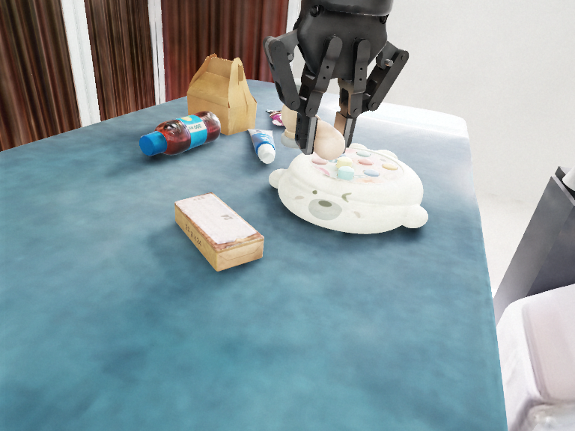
sensor-to-cardboard gable box at (217,90) distance (centimeters):
76.0
the drink bottle at (188,133) vs the mallet at (329,146) farther:
drink bottle
depth to the spot at (267,292) (centimeters):
37.3
sensor-to-spot at (379,315) distance (centimeters):
36.1
measured depth of the spot at (279,334) (centimeters):
32.8
the cardboard gable box at (217,90) to the mallet at (329,146) straight line (centimeters):
48.0
depth at the spot at (263,30) (centimeters):
149.2
distant one of the spot at (53,113), the spot at (234,63):
spot at (53,113)
